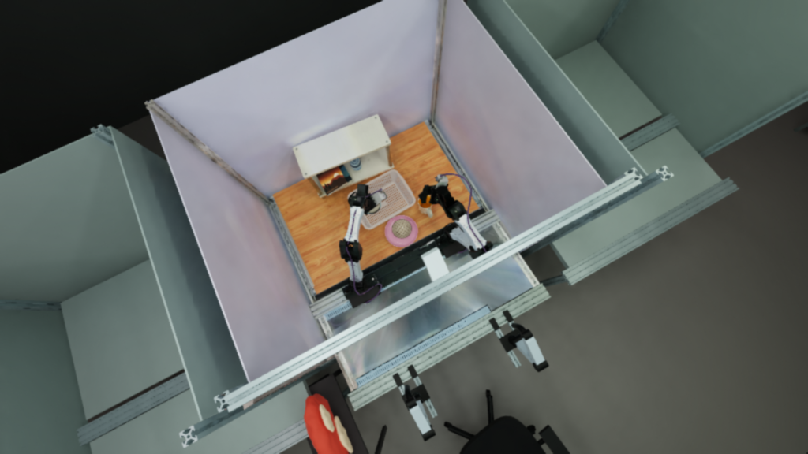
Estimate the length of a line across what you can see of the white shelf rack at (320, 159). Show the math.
Real size ≈ 50.1 cm
Opposite edges: (303, 175), (390, 140)
Size in pixels = √((390 − 303)² + (175 − 140)²) = 94 px
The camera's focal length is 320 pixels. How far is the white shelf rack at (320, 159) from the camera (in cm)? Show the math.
Depth = focal length × real size / size in pixels = 320 × 50.1 / 94 = 170.6 cm
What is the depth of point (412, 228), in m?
1.96
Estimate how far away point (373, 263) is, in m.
1.92
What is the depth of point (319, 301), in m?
1.87
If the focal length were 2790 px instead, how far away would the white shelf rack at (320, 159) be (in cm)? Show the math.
Depth = focal length × real size / size in pixels = 2790 × 50.1 / 94 = 1487.0 cm
